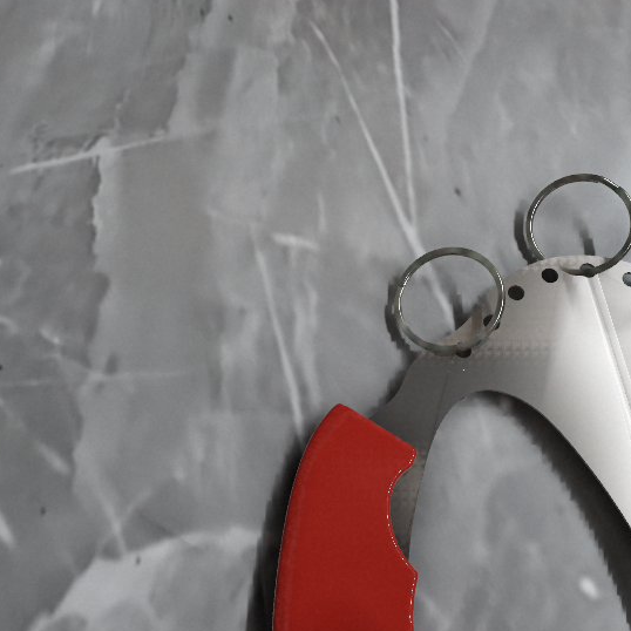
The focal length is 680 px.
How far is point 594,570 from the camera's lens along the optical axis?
0.134 meters

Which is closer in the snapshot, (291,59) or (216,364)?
(216,364)

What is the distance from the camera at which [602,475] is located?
134 millimetres

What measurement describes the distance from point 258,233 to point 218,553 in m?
0.072

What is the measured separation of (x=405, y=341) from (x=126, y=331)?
0.204 ft

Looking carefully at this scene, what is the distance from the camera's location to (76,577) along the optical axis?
134mm

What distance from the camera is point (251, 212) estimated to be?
6.46 inches

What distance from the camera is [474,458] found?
14.2cm

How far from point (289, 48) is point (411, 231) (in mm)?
62

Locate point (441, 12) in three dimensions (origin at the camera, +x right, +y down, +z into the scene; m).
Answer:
(0.035, -0.083, 0.187)

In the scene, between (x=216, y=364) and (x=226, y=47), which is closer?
(x=216, y=364)

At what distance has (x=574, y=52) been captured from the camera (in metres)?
0.182

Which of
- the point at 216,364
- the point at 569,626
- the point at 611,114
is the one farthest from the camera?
the point at 611,114

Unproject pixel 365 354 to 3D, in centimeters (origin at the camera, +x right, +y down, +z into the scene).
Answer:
(1.1, 0.9, 15.1)

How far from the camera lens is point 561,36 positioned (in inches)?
7.26

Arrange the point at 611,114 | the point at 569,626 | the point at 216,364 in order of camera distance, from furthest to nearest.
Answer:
1. the point at 611,114
2. the point at 216,364
3. the point at 569,626

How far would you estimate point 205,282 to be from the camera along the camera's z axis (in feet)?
0.516

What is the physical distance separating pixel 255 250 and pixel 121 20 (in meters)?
0.079

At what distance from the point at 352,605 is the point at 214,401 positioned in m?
0.051

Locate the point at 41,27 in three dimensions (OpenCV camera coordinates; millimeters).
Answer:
(-73, -76, 185)

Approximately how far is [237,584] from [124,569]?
0.022 m

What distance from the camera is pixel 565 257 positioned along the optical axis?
0.510 feet
